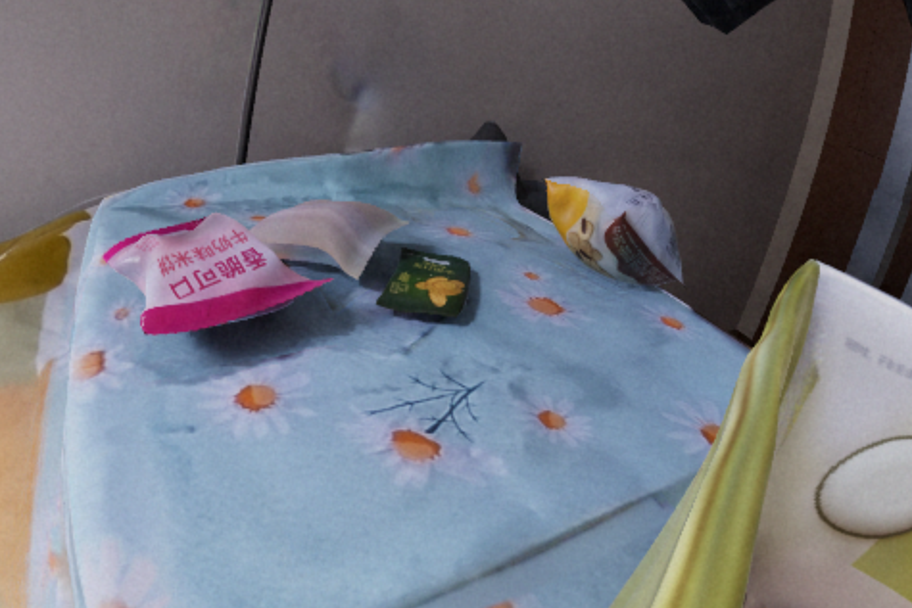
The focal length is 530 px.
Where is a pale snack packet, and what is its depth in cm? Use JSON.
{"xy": [313, 234], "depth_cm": 33.2}
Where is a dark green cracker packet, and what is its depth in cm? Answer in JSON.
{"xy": [427, 275], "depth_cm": 34.9}
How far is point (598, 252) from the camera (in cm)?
39.5
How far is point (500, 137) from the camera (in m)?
0.995
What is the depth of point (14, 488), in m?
0.293
